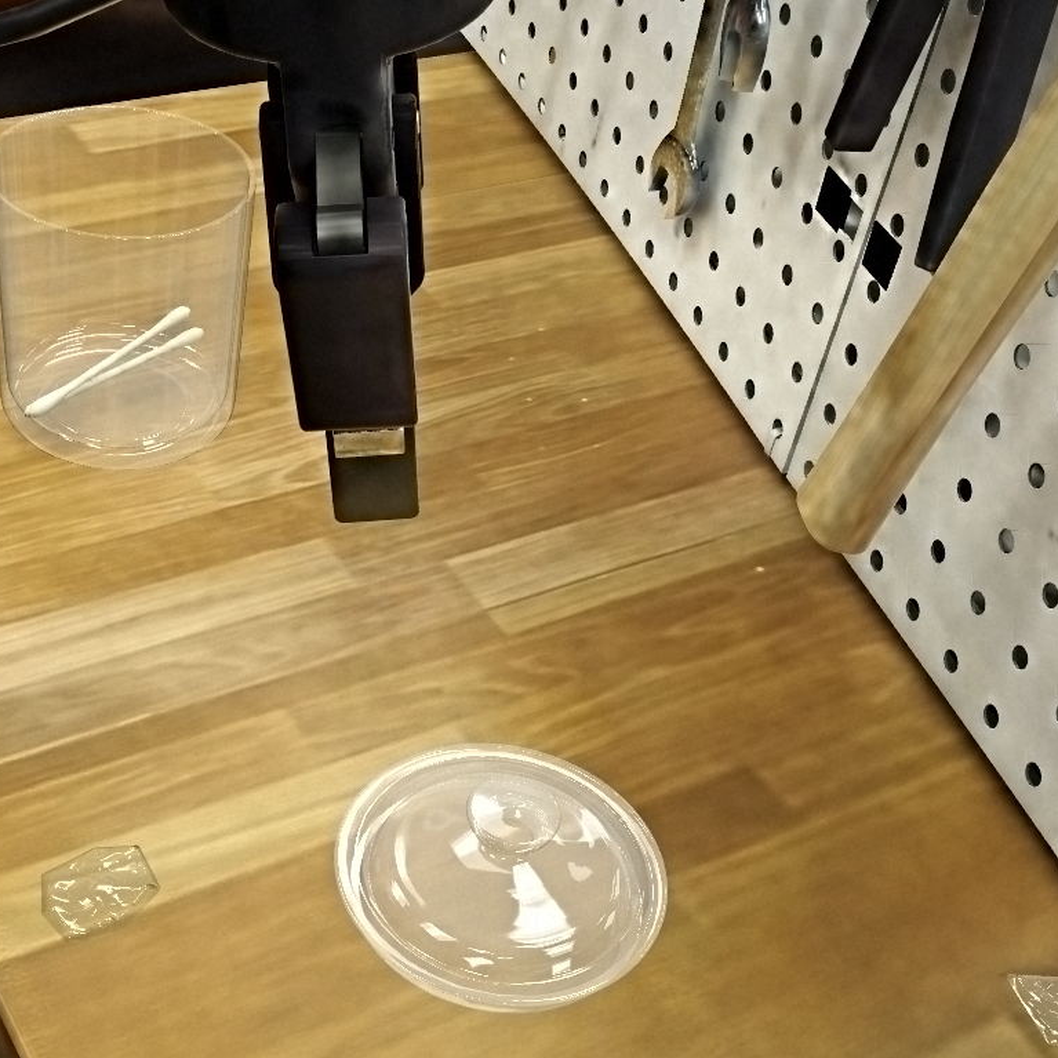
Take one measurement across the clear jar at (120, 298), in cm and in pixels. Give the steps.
True size ≈ 12.6 cm
Edge pixels: (120, 106), (120, 468)
Apparent size = 468 - 106 = 362 px
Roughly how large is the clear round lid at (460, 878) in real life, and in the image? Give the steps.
True size ≈ 9.3 cm
Edge pixels: (335, 878), (666, 878)
Apparent size = 666 - 335 = 331 px
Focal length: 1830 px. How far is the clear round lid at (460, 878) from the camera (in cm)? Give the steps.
Distance from the camera = focal length × true size / apparent size = 1830 × 9.3 / 331 = 51.4 cm
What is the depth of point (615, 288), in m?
0.769
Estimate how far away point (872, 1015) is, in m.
0.499
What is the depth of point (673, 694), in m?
0.586
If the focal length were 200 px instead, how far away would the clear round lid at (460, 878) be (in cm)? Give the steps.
Distance from the camera = focal length × true size / apparent size = 200 × 9.3 / 331 = 5.6 cm
